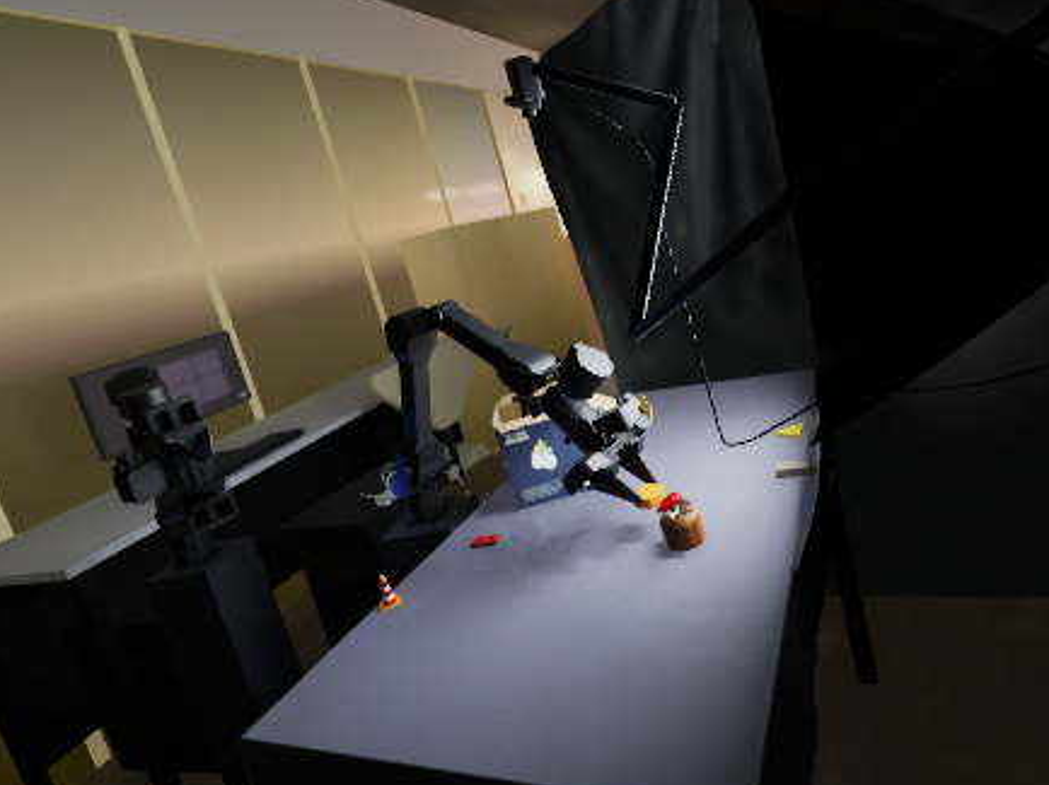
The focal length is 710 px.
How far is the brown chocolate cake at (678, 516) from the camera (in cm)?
91.5
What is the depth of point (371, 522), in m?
1.708
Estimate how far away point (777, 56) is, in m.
1.106
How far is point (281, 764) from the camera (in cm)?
76.3
